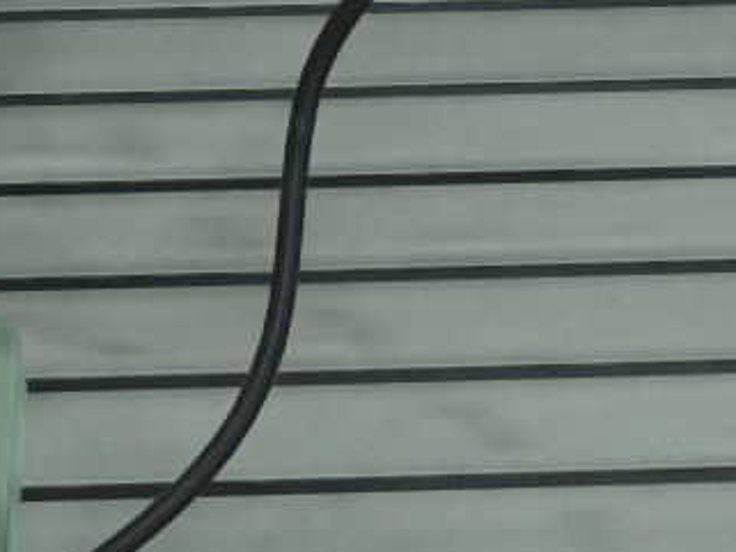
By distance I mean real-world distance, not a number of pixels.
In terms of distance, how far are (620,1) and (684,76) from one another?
0.105ft

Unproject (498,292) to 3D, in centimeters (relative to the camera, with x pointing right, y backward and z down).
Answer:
(2.7, -65.2, 0.3)

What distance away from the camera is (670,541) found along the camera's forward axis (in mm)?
599

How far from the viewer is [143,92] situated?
2.306 feet

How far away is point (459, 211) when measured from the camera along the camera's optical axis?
671 millimetres

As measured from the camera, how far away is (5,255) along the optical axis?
2.175 ft

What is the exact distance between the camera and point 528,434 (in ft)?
2.038

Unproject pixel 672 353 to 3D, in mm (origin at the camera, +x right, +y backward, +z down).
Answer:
(62, -637, 16)

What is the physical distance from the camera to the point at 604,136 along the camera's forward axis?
688 millimetres

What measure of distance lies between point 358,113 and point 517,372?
0.287ft

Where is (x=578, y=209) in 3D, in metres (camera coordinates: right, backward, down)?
(0.045, -0.670, -0.014)

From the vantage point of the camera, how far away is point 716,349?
2.093 ft

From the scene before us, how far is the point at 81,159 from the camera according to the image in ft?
2.249

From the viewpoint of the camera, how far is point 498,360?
2.089 ft
